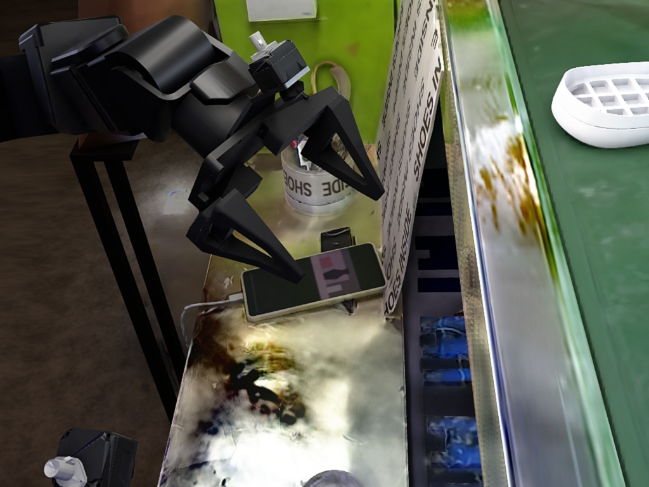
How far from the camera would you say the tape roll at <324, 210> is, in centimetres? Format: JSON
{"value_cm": 97.3}

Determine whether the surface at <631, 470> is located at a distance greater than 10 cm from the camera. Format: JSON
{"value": true}

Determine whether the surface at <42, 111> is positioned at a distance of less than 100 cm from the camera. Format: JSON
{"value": true}

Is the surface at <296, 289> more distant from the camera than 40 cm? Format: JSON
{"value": true}

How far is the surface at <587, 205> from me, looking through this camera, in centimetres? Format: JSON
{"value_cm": 46.3}

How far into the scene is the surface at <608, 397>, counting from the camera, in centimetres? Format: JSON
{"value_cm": 36.1}

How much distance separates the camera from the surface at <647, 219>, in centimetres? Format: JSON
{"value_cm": 45.0}

